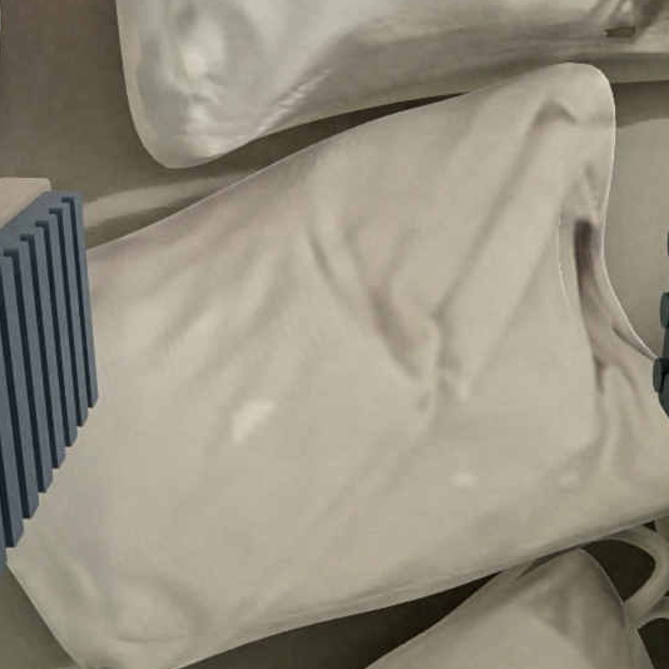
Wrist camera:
The alignment correction needed for the surface at 563,8 in the end effector's frame is 39 mm right and 16 mm up.
The surface at 167,241 lies roughly 134 mm from the fingertips.
Along where the gripper points, the separation between its tips and the surface at 563,8 is 140 mm.
